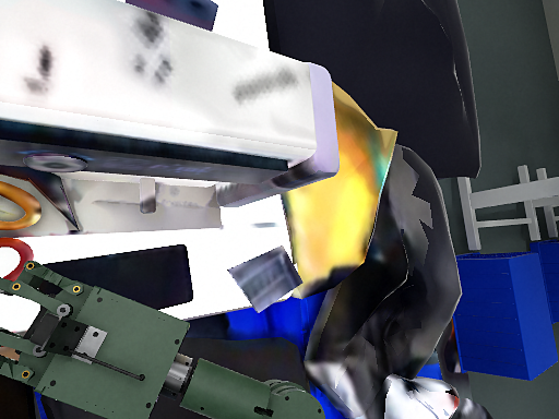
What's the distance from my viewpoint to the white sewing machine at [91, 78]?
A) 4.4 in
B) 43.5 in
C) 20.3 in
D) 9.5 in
D)
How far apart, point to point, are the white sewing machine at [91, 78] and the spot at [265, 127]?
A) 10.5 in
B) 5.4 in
B)
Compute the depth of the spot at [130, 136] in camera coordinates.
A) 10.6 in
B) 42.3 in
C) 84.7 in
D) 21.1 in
A)
